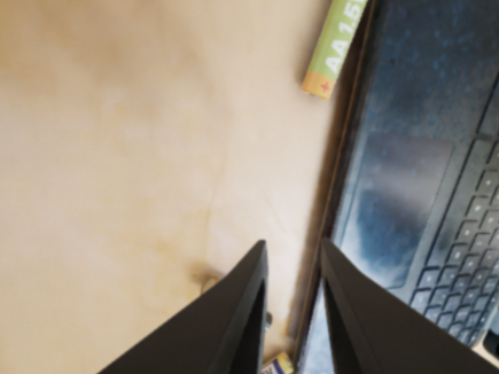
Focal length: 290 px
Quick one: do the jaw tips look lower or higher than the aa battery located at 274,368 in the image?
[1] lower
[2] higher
2
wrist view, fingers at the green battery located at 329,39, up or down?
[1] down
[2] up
2
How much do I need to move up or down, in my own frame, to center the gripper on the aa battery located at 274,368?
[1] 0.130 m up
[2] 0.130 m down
2
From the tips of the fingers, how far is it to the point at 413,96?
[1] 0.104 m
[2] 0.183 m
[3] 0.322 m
1
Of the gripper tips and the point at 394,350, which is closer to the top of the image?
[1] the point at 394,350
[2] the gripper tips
2
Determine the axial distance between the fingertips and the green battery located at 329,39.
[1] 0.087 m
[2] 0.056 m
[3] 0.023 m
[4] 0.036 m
2
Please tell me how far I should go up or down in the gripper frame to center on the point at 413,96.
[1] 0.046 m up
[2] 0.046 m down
1
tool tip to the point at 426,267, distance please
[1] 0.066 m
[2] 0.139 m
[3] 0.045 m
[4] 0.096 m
2
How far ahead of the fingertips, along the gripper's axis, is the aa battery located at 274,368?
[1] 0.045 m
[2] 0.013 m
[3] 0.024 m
3
